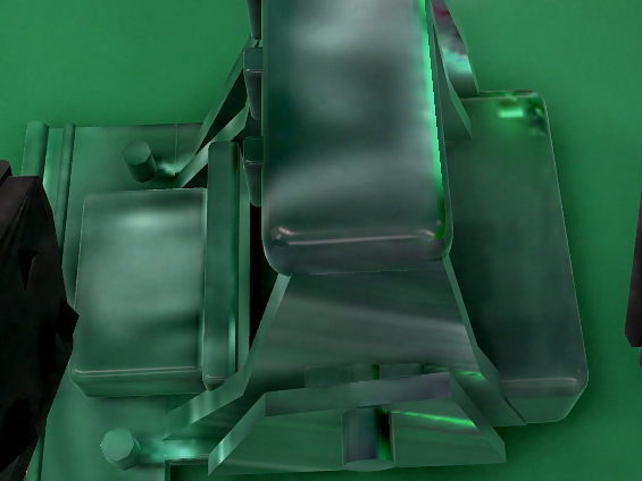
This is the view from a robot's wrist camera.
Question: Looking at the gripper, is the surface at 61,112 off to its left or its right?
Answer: Left, that's it.

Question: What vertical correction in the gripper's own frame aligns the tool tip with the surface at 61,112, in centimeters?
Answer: Go 1.9 cm down.

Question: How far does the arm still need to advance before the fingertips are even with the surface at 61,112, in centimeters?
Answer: The surface at 61,112: 7.6 cm.

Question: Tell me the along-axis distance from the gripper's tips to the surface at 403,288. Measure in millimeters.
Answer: 6 mm more.

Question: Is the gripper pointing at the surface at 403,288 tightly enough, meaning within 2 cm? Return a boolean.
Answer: true

